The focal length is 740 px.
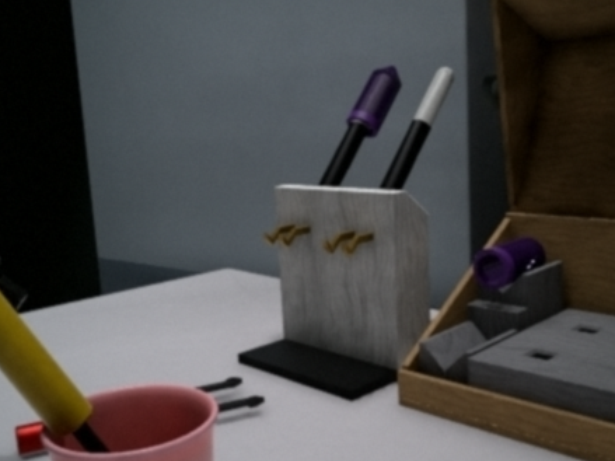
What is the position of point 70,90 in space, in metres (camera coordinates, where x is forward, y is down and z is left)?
(1.755, -0.334, 0.564)

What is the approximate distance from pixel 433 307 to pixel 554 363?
463mm

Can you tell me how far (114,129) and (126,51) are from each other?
13.6 centimetres

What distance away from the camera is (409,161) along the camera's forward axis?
0.559m

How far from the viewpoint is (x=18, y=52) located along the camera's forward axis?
1874 millimetres

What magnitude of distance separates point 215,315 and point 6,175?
1.490 m

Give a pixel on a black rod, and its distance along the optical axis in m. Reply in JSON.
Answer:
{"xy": [328, 177], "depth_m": 0.600}

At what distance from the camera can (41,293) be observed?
1997 millimetres

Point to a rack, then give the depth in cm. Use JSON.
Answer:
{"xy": [357, 322], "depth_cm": 55.8}

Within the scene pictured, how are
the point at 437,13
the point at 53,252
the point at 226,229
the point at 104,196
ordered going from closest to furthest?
the point at 437,13 < the point at 226,229 < the point at 104,196 < the point at 53,252

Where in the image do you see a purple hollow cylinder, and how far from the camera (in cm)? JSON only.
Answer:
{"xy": [491, 275], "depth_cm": 52.7}

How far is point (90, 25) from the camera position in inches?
49.14

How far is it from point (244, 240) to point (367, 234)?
580mm

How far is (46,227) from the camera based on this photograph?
192.4 cm

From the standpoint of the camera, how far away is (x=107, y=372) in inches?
23.27

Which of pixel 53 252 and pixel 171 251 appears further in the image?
pixel 53 252

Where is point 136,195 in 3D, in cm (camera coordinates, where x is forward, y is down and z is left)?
(124.1, -5.9, 28.8)

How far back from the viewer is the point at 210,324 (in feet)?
2.331

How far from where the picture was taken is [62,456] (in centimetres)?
26.0

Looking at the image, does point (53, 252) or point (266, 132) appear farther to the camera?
point (53, 252)
